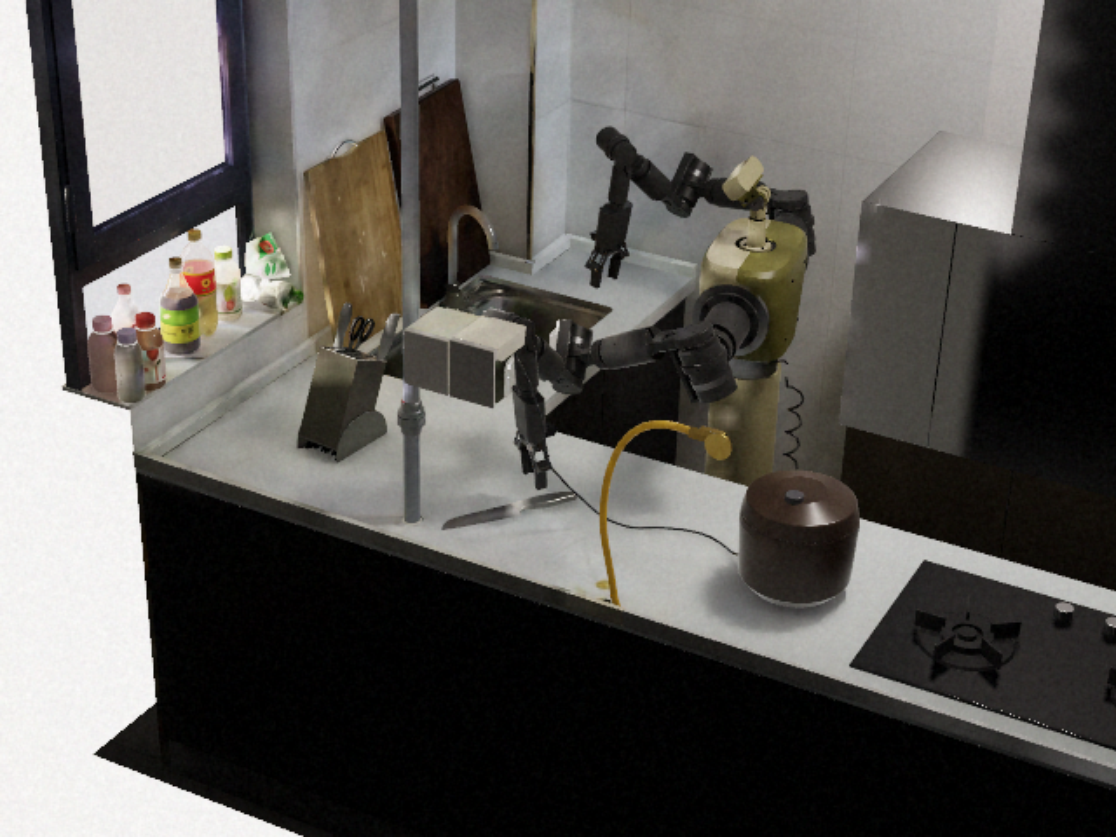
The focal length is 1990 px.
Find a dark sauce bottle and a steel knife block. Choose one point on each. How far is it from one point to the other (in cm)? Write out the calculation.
Dark sauce bottle: pixel (176, 335), depth ≈ 433.9 cm
Steel knife block: pixel (328, 422), depth ≈ 427.2 cm
Offset in the image plane ≈ 39.2 cm
Depth offset = 433.9 − 427.2 = 6.7 cm
Distance = √(offset in the image plane² + depth offset²) = √(39.2² + 6.7²) = 39.8 cm
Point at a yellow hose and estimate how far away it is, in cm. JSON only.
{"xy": [614, 593], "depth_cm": 383.7}
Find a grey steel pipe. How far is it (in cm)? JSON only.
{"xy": [408, 173], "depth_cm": 371.1}
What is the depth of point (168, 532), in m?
4.278
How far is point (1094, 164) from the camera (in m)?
3.004
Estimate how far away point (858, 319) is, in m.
3.295
